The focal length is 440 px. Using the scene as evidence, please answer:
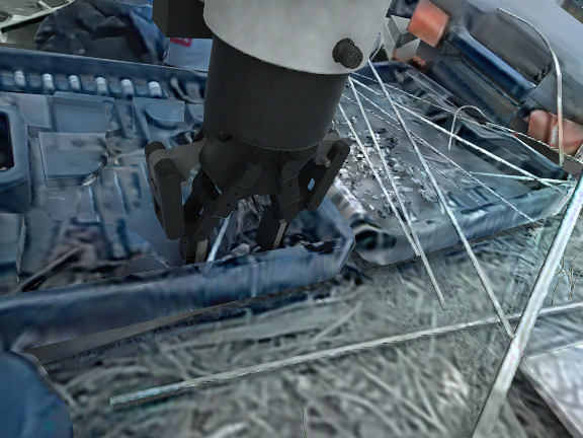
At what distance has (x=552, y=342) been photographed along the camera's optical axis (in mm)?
392

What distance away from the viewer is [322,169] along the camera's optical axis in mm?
310

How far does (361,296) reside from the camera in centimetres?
39.0

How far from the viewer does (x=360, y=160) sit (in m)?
0.50

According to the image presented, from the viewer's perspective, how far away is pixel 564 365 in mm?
338

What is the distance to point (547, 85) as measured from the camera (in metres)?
0.51

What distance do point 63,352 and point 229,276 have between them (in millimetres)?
126

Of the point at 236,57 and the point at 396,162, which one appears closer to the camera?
the point at 236,57

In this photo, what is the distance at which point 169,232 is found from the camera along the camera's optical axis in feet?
0.87

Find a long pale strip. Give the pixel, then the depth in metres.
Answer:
[532, 304], 0.340 metres

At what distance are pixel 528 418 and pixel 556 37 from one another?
468mm

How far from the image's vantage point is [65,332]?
0.25 meters

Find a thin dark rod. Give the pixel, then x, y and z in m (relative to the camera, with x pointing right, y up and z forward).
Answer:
[71,257], at (-0.147, -0.025, 0.288)

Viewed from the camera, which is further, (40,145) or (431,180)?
(431,180)

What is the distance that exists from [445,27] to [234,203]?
46.5 centimetres

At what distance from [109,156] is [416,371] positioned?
0.32 metres

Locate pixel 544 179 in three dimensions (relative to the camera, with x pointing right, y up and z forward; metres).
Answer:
(0.260, 0.040, 0.463)

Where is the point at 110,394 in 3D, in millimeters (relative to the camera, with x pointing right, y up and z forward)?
(-120, -117, 287)

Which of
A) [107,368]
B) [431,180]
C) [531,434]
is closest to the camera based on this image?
[107,368]
